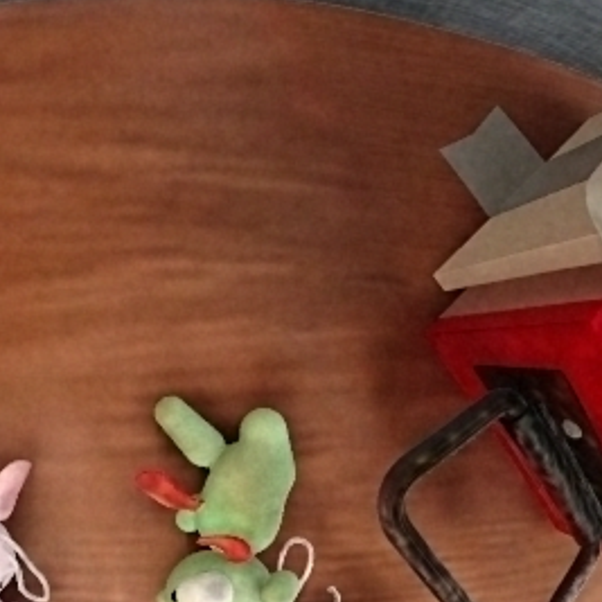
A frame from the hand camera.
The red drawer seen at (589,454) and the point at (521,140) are 136 millimeters apart.
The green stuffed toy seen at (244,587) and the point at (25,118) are 174 millimeters apart.
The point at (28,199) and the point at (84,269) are 33 millimeters apart.
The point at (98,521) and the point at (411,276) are 141 millimeters apart.
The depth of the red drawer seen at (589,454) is 132 millimeters.
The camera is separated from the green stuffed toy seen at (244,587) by 131 millimeters.
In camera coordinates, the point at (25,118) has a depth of 159 millimeters.
